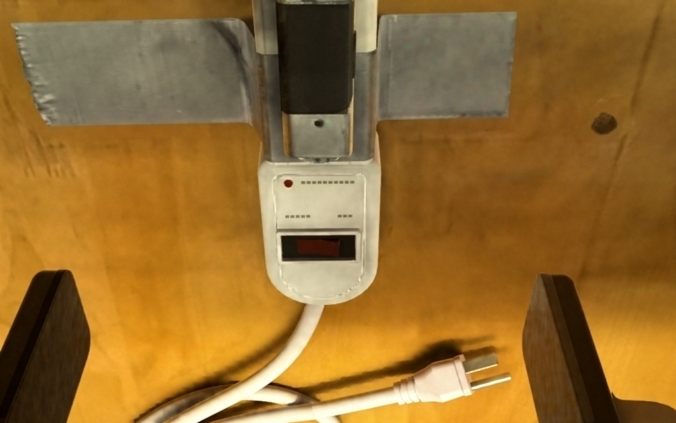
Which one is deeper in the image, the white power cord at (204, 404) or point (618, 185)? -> The white power cord at (204, 404).
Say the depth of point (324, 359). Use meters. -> About 0.407 meters.
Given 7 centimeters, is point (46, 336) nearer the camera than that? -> Nope.
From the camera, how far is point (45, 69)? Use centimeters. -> About 29.6 centimeters.
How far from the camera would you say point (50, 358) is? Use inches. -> About 5.3 inches.
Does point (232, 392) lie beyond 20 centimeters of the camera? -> Yep.
